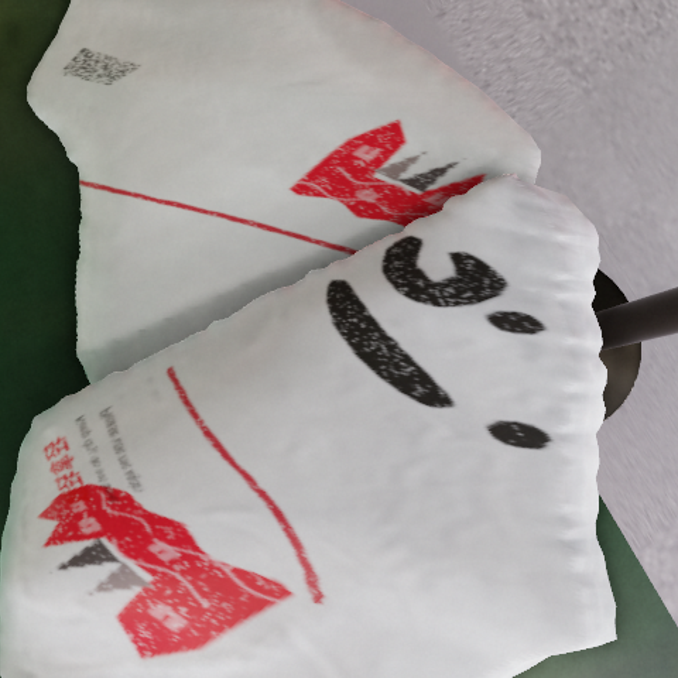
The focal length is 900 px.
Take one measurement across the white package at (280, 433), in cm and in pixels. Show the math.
Physical span ~ 42.2 cm
Edges: (22, 443), (602, 421)
Span in pixels = sqrt((602 - 22)**2 + (443 - 421)**2) = 580 px
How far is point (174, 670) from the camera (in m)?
0.565
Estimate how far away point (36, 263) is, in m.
0.654
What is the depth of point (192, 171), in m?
0.637
